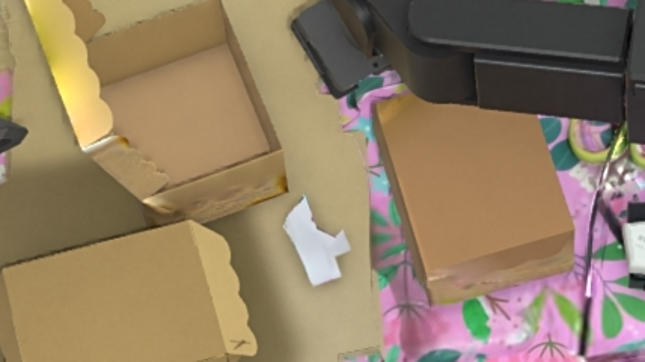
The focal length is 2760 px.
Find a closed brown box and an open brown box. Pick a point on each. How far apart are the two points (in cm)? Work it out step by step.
Closed brown box: pixel (181, 284), depth ≈ 197.9 cm
Open brown box: pixel (189, 157), depth ≈ 210.0 cm
Gap in the image plane ≈ 9.7 cm
Depth gap = 210.0 - 197.9 = 12.1 cm
Total distance = √(gap in the image plane² + depth gap²) = √(9.7² + 12.1²) = 15.5 cm
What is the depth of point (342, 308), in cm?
203.5
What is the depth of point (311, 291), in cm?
204.3
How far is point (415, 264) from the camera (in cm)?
198.9
